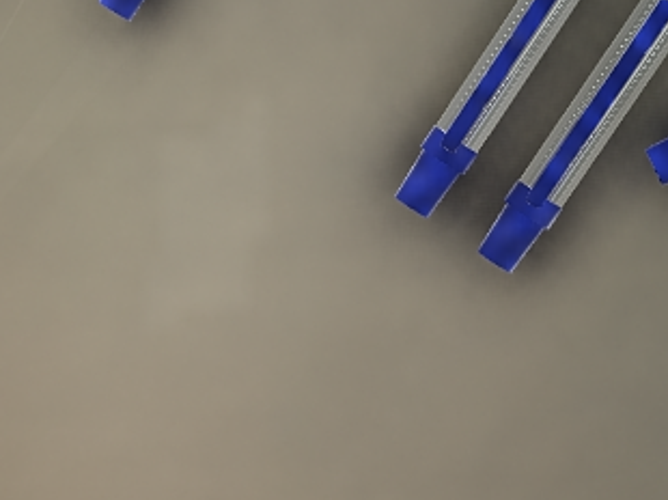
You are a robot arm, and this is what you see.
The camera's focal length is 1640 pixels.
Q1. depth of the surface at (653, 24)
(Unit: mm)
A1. 256 mm

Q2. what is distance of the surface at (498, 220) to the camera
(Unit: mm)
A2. 266 mm

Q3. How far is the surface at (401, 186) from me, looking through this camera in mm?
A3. 269 mm

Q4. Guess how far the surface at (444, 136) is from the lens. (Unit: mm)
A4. 262 mm

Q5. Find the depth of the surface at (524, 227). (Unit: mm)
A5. 263 mm

